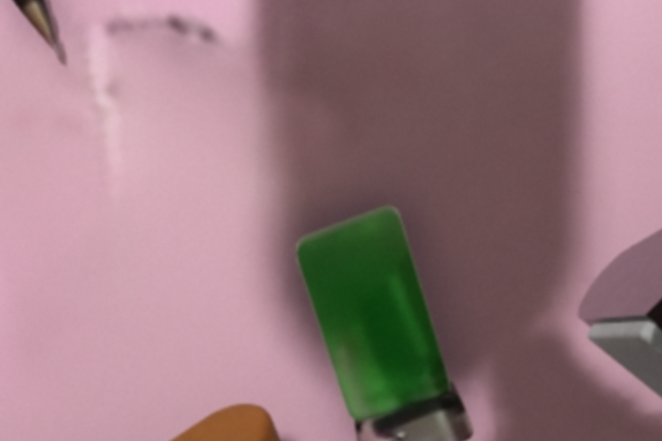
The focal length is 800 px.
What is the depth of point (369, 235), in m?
0.209
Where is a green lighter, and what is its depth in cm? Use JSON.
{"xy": [415, 415], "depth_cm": 22.5}
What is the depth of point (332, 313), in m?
0.213
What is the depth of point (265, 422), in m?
0.137
